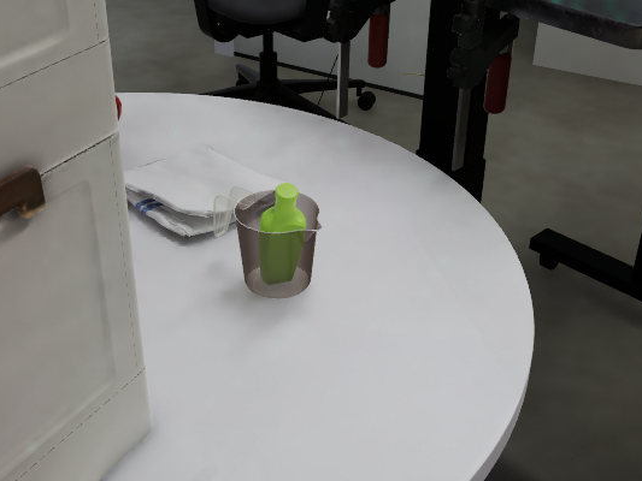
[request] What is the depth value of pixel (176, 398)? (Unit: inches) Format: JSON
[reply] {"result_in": 31.5}
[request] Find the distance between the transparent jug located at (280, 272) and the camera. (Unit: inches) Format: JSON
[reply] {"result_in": 35.2}
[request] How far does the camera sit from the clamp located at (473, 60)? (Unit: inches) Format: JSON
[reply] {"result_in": 42.6}
